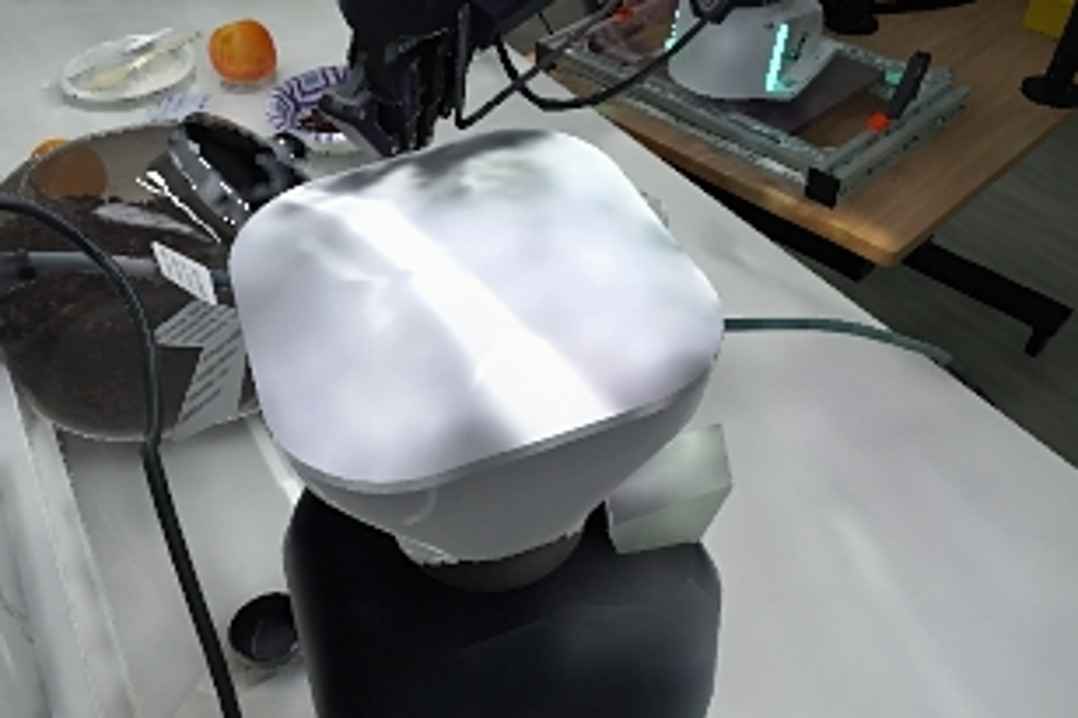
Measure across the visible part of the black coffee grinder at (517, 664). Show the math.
True size ≈ 14.1 cm
Opposite edges: (315, 705), (720, 624)
Size in pixels = √((720 - 315)² + (705 - 624)²) = 413 px
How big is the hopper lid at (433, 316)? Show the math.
True size ≈ 11.9 cm
Opposite edges: (252, 368), (682, 245)
Size in pixels = √((682 - 252)² + (368 - 245)²) = 447 px
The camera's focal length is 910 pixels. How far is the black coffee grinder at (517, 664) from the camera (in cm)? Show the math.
Depth = focal length × true size / size in pixels = 910 × 14.1 / 413 = 31.1 cm
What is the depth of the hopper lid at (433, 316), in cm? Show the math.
Depth = focal length × true size / size in pixels = 910 × 11.9 / 447 = 24.2 cm
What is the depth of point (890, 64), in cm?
115.6
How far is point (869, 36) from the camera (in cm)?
128.8
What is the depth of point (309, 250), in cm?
25.1
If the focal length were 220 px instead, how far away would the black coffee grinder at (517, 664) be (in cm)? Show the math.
Depth = focal length × true size / size in pixels = 220 × 14.1 / 413 = 7.5 cm
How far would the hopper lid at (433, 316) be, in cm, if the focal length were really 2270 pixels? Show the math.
Depth = focal length × true size / size in pixels = 2270 × 11.9 / 447 = 60.4 cm
